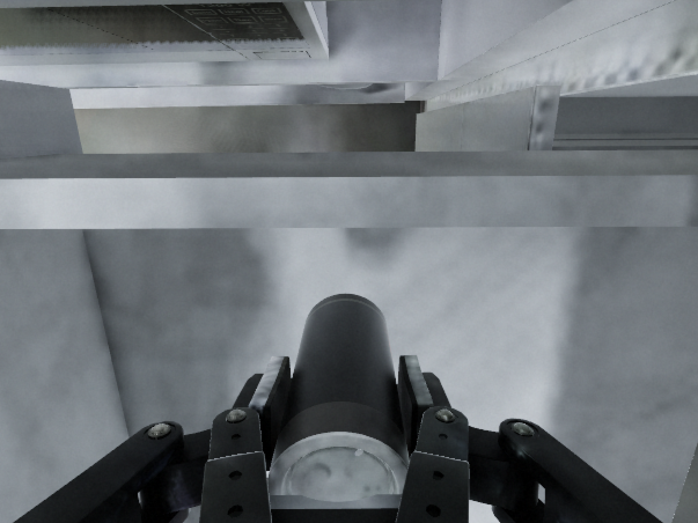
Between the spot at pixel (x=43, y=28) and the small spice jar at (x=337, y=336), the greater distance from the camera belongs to the spot at pixel (x=43, y=28).
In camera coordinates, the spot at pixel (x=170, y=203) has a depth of 5 inches.
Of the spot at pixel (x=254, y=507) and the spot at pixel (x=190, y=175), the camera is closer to the spot at pixel (x=254, y=507).
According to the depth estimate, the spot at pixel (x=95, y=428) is 11 inches from the camera.
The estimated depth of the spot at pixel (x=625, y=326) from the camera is 11 inches.
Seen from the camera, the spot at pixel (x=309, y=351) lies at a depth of 6 inches.
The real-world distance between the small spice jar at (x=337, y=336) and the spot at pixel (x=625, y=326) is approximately 9 inches.
